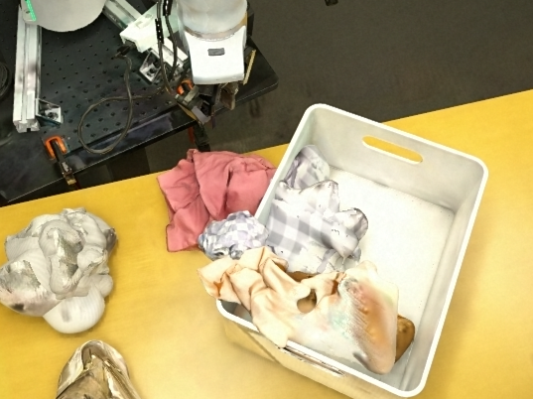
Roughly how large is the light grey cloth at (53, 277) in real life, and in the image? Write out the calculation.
Physical size ≈ 18.3 cm
Opposite edges: (35, 316), (86, 209)
Apparent size = √((86 - 35)² + (316 - 209)²) = 119 px
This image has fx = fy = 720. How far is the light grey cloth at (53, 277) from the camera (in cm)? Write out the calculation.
Distance from the camera = focal length × physical size / apparent size = 720 × 18.3 / 119 = 110.7 cm
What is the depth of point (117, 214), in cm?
125.2
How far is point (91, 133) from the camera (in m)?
1.334
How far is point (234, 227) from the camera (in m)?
1.038
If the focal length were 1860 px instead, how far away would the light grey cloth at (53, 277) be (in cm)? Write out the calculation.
Distance from the camera = focal length × physical size / apparent size = 1860 × 18.3 / 119 = 286.0 cm
